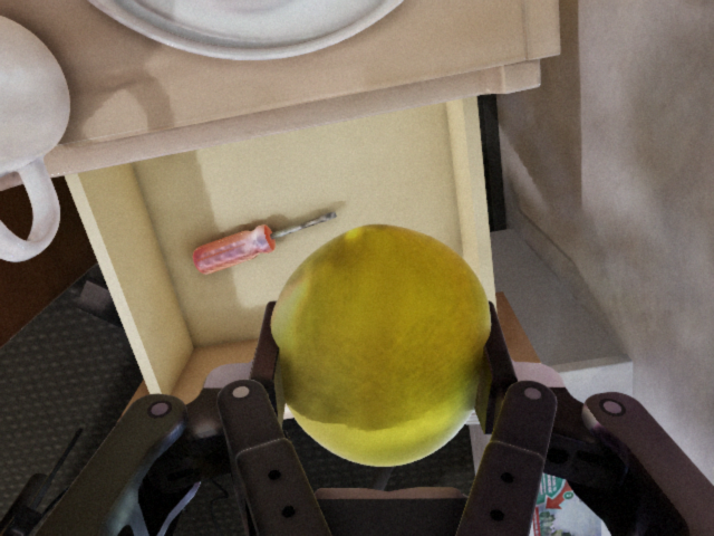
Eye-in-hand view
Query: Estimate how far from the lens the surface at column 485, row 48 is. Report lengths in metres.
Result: 0.313 metres
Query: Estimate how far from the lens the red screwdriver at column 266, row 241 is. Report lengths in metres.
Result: 0.529 metres
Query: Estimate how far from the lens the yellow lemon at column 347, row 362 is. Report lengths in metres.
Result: 0.139 metres
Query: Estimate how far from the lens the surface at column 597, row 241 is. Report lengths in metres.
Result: 0.579 metres
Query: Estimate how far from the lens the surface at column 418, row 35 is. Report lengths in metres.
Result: 0.311 metres
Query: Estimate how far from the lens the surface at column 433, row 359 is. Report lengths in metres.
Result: 0.140 metres
